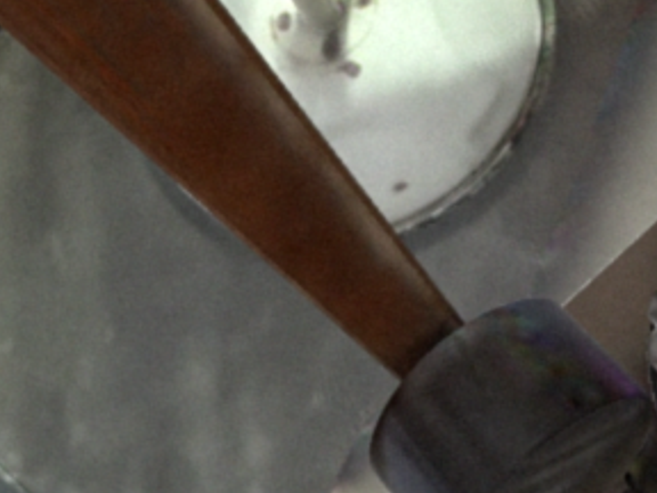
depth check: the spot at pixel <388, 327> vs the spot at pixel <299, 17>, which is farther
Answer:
spot at pixel <299, 17>
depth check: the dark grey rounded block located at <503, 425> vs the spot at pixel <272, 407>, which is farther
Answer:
spot at pixel <272, 407>
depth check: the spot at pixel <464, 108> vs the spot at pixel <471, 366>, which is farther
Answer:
spot at pixel <464, 108>
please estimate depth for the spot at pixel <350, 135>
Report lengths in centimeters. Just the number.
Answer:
106.4
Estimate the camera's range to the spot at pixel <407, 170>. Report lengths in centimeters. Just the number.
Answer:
105.1
